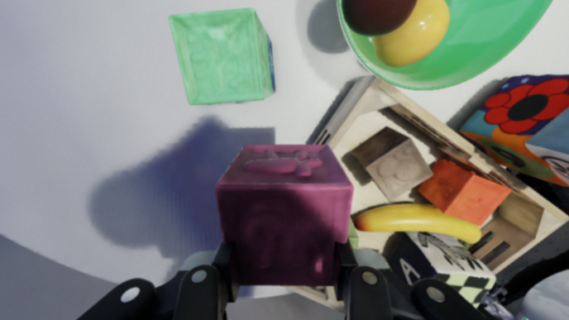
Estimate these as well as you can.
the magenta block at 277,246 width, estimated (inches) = 2.1
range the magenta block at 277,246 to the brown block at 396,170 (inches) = 7.0
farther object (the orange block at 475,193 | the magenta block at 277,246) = orange block
